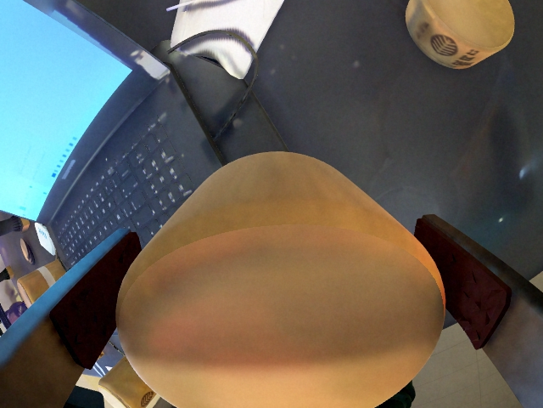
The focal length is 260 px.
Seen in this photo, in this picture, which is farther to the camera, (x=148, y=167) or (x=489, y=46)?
(x=148, y=167)

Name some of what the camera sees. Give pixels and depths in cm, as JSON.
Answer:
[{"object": "wooden cylinder", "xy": [233, 258], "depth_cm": 3.8}]

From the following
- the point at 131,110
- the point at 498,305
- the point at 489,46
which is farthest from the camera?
the point at 131,110

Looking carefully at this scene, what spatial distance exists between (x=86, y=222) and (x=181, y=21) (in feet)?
0.961

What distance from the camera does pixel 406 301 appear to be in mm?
42

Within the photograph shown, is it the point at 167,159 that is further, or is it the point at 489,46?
the point at 167,159

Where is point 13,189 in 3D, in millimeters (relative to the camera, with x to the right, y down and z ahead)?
(-382, -21, 241)

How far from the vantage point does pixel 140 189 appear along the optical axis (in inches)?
9.95

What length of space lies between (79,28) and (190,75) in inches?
4.76

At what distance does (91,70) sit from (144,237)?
188 mm

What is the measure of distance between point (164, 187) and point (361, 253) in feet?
0.786

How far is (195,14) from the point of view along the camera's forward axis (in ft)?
0.695

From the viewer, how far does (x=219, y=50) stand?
0.207 m

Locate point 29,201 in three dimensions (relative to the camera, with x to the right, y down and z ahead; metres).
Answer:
(-0.380, -0.005, 0.274)

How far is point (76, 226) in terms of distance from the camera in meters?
0.312

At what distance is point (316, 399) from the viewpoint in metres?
0.054

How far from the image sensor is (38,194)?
0.272 m

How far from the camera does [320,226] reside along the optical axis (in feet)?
0.126
